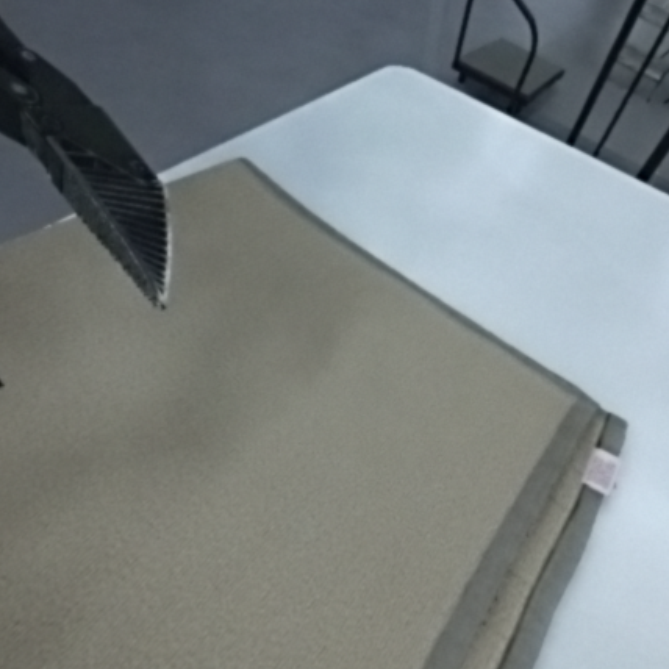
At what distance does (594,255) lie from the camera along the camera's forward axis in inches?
13.88

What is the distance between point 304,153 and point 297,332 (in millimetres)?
242

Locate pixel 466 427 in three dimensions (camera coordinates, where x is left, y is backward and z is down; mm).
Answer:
(-89, -225, 63)

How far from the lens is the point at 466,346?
0.270m

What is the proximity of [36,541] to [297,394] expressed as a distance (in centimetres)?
13.4

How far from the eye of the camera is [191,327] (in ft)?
0.925

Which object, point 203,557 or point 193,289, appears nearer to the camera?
point 203,557

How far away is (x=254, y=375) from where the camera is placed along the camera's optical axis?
258mm

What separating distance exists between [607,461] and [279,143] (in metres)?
0.435

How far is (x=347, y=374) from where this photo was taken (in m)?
0.254

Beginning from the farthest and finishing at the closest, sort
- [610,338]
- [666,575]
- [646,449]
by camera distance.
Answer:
[610,338] > [646,449] > [666,575]

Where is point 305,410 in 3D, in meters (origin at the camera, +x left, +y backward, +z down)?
(0.013, -0.239, 0.051)

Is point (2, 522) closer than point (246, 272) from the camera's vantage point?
Yes

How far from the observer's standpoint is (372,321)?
28.2 cm

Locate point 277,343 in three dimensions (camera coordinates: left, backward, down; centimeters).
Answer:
(3.2, -27.2, 1.0)

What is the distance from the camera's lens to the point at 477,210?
1.290 ft

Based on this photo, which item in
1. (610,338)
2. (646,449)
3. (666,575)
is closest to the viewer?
(666,575)

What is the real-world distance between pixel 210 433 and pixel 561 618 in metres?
0.228

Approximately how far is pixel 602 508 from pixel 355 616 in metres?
0.171

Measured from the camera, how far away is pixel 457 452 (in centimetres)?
21.4

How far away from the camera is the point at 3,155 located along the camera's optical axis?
181.0 centimetres

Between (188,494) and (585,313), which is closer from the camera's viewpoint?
(188,494)

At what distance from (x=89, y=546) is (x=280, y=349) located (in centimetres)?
13.9
